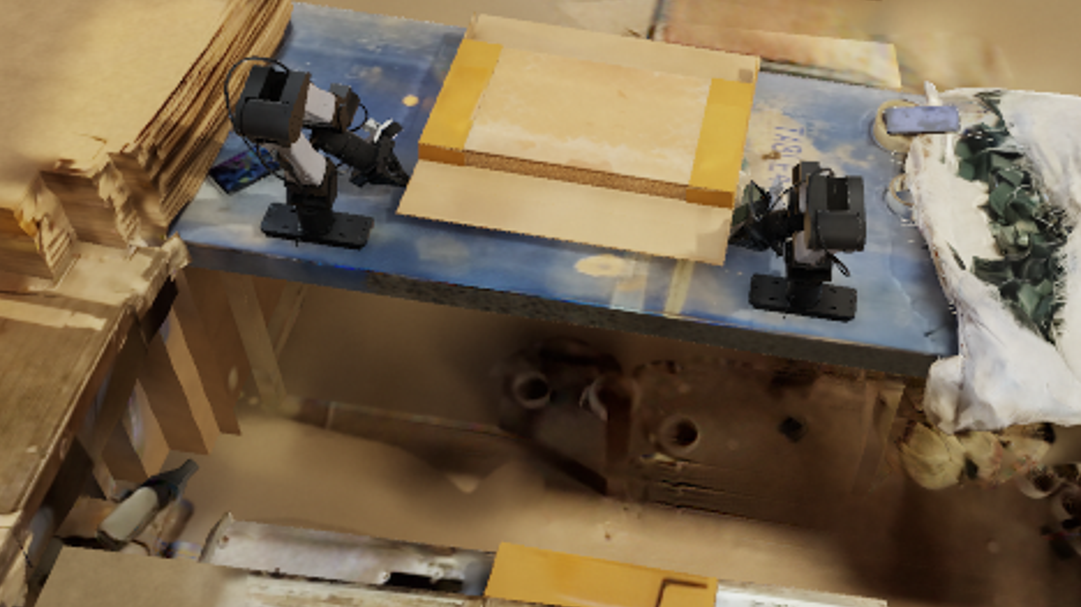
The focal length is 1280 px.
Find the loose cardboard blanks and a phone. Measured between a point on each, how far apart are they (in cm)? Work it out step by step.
Loose cardboard blanks: at (100, 268), depth ≈ 225.9 cm
Phone: at (908, 121), depth ≈ 264.6 cm
Offset in the image plane ≈ 151.5 cm
Depth offset = 264.6 − 225.9 = 38.7 cm
Distance = √(offset in the image plane² + depth offset²) = √(151.5² + 38.7²) = 156.4 cm
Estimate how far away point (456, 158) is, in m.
2.486
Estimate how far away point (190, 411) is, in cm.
269.0
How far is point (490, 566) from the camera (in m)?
1.856
